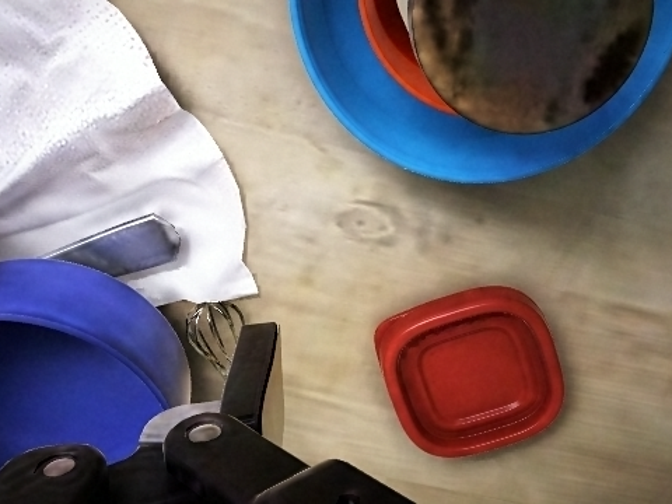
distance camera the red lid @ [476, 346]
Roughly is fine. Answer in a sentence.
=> Seen from the camera, the red lid @ [476, 346] lies at a depth of 31 cm.
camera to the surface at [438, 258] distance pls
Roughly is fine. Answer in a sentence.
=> In this image, the depth of the surface at [438, 258] is roughly 30 cm.
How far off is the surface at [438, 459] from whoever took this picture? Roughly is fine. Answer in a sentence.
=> The camera sees the surface at [438, 459] at a depth of 34 cm.
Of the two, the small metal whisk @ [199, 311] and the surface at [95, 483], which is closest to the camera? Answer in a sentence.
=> Of the small metal whisk @ [199, 311] and the surface at [95, 483], nearest the camera position is the surface at [95, 483].
